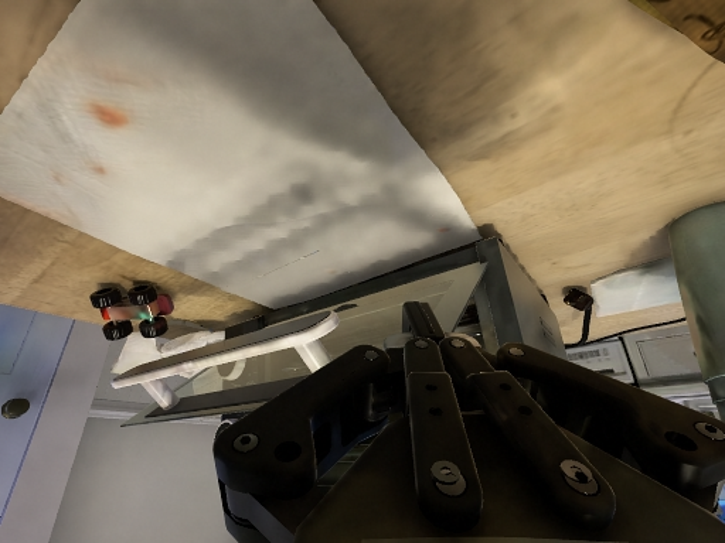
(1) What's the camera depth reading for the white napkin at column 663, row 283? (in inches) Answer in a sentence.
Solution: Relative to the camera, the white napkin at column 663, row 283 sits at a depth of 16.6 inches.
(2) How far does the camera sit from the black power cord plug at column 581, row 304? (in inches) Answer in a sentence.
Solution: The distance between the lens and the black power cord plug at column 581, row 304 is 16.6 inches.
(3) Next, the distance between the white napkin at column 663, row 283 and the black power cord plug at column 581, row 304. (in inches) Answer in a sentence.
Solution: The white napkin at column 663, row 283 and the black power cord plug at column 581, row 304 are 3.9 inches apart.
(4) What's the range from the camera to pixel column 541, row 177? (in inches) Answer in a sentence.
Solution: Measured from the camera, pixel column 541, row 177 is 10.2 inches away.
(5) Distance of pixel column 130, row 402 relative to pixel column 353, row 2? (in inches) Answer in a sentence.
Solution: The straight-line distance between pixel column 353, row 2 and pixel column 130, row 402 is 63.4 inches.
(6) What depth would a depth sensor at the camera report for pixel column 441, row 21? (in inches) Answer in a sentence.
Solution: The camera is separated from pixel column 441, row 21 by 6.5 inches.
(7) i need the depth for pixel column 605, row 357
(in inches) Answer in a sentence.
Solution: The camera is separated from pixel column 605, row 357 by 51.8 inches.
